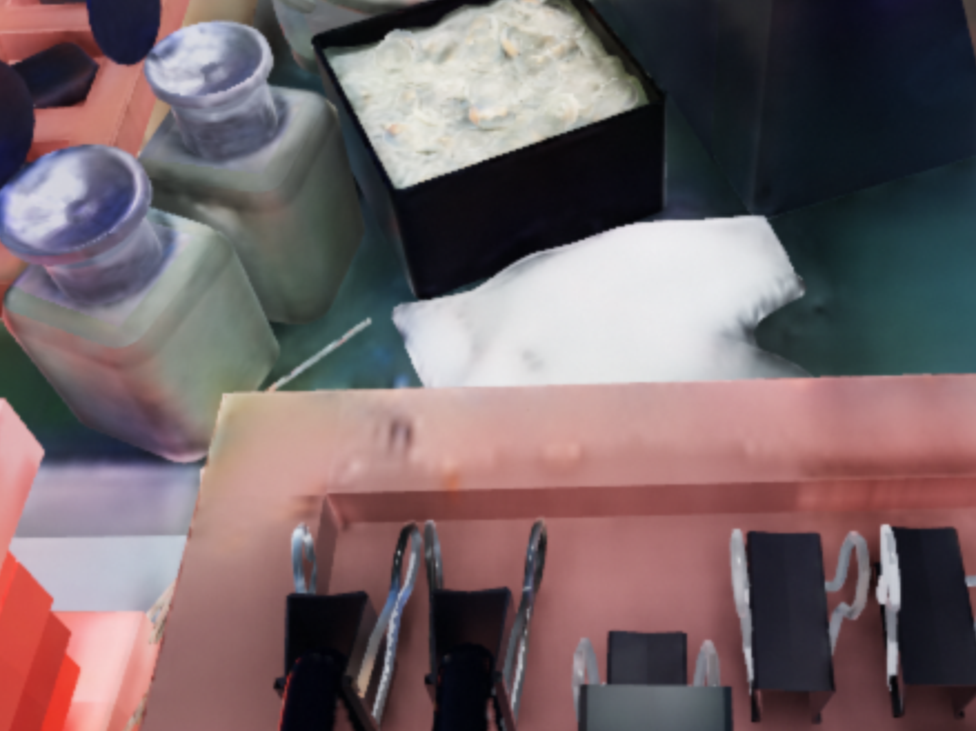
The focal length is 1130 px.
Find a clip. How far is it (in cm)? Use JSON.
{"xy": [779, 621], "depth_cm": 21.5}
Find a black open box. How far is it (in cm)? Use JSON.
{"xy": [514, 196], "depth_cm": 38.5}
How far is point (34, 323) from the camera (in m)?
0.320
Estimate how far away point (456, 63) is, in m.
0.415
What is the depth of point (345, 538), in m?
0.249
